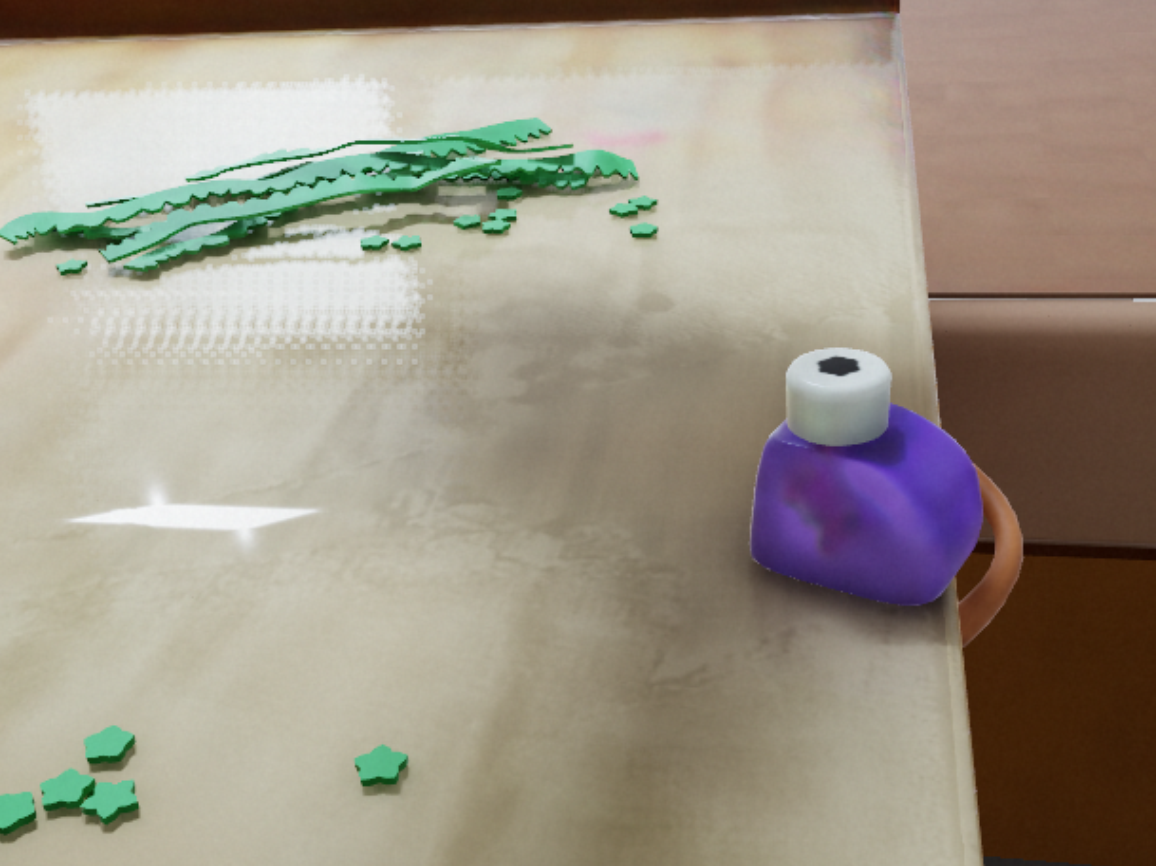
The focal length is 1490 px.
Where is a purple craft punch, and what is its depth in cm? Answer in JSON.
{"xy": [815, 511], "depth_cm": 22.3}
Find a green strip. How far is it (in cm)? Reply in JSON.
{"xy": [321, 169], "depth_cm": 38.7}
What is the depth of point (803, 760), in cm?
19.5
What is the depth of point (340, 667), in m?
0.219
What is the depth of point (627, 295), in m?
0.327
